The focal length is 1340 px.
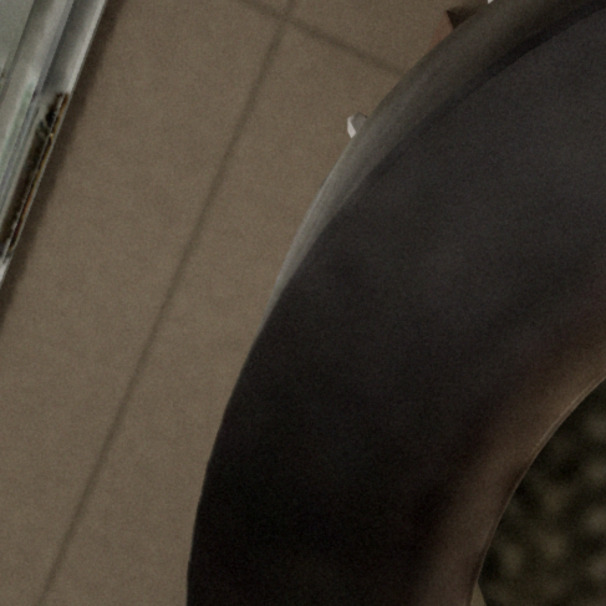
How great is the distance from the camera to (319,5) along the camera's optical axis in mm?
873

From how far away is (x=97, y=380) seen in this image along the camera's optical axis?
3.140ft

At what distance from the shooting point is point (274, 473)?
0.206 ft

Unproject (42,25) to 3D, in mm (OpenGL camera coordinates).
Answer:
(-166, 177, -892)

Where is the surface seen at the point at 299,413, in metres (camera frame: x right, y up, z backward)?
(0.000, -0.005, -0.062)

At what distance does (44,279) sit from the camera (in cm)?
93.8

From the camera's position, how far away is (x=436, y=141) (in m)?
0.06

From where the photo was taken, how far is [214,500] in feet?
0.21

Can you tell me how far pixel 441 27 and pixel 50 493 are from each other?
0.44 meters

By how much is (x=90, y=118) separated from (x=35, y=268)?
0.11m

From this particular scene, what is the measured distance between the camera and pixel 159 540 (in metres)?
0.99

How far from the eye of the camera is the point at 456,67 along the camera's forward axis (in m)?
0.06

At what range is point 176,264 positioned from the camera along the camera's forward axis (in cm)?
92.9

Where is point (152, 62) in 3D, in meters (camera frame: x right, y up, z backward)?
(-0.096, 0.154, -0.891)

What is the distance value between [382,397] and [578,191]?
1.3 cm
